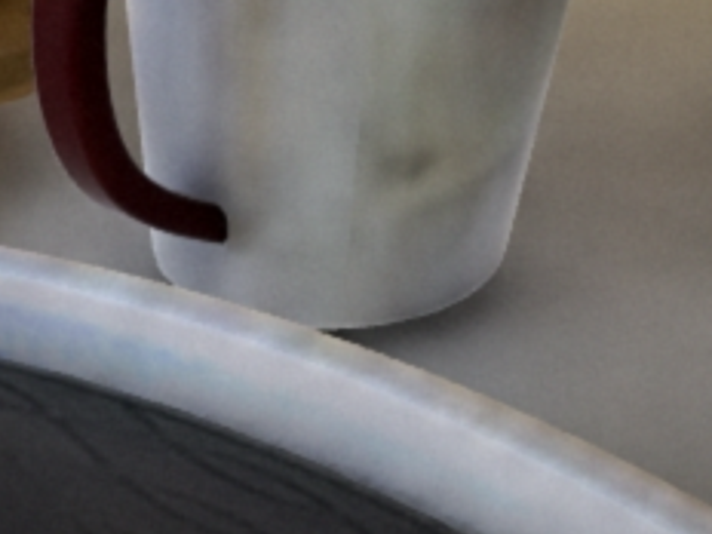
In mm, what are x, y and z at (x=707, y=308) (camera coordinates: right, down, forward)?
(64, 8, 288)

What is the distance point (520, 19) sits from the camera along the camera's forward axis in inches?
10.02

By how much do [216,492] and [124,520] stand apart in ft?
0.042

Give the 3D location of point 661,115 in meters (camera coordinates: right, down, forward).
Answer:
(0.074, -0.037, 0.382)

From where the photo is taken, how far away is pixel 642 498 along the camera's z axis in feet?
0.545

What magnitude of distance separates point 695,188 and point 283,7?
0.435 ft

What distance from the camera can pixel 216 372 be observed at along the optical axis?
0.663 ft

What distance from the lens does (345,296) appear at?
0.267m

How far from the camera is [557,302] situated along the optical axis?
289mm

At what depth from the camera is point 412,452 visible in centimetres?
18.6

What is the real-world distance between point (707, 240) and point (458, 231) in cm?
6.9

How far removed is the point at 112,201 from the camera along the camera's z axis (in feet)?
0.800

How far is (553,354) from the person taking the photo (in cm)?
27.0

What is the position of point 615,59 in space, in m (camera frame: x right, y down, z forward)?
(0.070, -0.057, 0.422)

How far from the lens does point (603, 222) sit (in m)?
0.322
